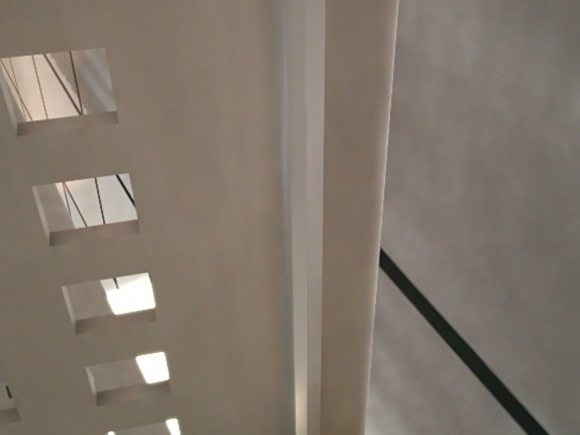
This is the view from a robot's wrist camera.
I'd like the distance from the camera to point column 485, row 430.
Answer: Estimated at 10.6 centimetres.
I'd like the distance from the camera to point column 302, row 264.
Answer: Estimated at 6.5 centimetres.
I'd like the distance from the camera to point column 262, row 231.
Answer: Estimated at 6.5 centimetres.
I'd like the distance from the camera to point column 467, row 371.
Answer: Estimated at 10.5 centimetres.
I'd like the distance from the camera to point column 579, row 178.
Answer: Estimated at 7.5 centimetres.
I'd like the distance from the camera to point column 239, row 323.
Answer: Estimated at 7.2 centimetres.
